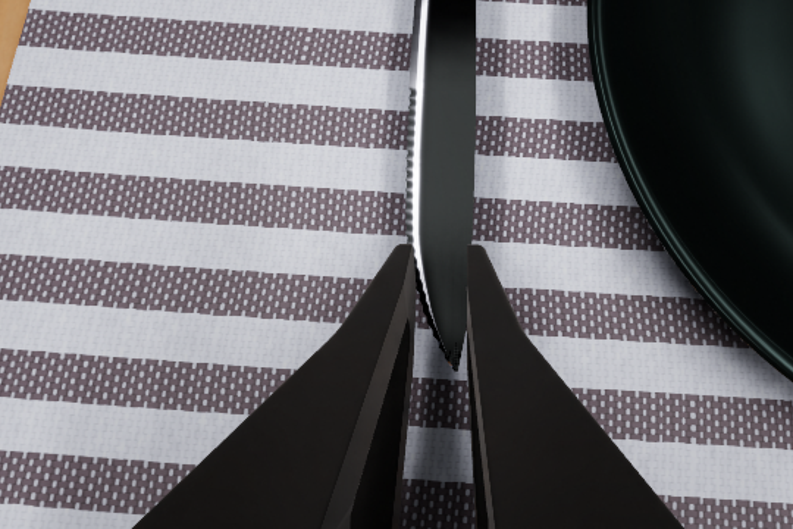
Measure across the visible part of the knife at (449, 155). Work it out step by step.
True span ≈ 1.5 cm
Edges: (406, 154), (475, 156)
Span in pixels = √((475 - 406)² + (156 - 154)²) = 69 px
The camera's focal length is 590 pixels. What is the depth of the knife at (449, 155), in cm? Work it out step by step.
Distance from the camera = focal length · true span / span in pixels = 590 · 1.5 / 69 = 12.8 cm
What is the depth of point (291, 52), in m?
0.161
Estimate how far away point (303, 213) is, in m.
0.150
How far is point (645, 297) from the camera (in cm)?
14.6
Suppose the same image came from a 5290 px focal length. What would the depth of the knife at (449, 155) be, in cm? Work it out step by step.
Distance from the camera = focal length · true span / span in pixels = 5290 · 1.5 / 69 = 115.0 cm
